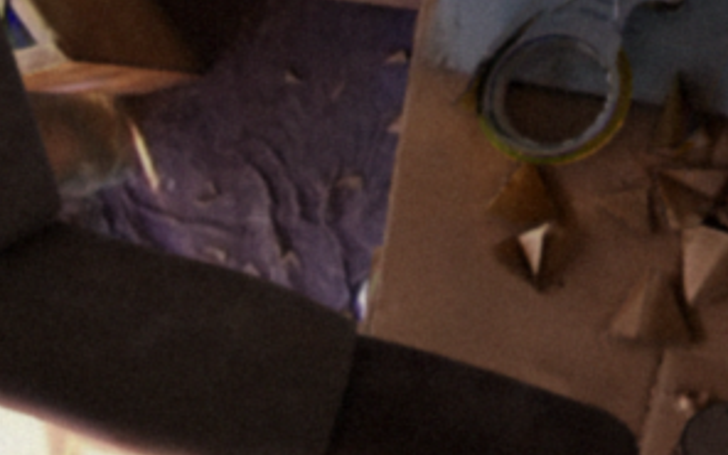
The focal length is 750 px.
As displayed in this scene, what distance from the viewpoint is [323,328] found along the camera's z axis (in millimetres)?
298

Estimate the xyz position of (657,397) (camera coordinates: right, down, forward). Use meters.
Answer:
(0.209, 0.127, 0.599)

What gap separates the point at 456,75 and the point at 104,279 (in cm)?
40.3

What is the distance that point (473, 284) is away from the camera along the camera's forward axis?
0.632 m

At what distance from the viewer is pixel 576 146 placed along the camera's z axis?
21.22 inches

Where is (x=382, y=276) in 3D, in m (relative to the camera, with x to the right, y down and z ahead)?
(0.013, 0.043, 0.654)

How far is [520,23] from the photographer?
54.3cm

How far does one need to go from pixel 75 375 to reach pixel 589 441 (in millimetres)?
197

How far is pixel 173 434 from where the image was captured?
27.5cm

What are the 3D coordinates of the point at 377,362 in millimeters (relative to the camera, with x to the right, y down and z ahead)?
(5, 55, 309)

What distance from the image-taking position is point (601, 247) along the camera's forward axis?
602 millimetres

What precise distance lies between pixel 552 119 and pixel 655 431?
242 mm

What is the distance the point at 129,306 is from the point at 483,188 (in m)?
0.394

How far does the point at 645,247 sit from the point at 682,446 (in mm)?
301

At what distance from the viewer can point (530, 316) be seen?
0.621m

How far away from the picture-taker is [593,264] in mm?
605

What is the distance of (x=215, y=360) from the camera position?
0.273m
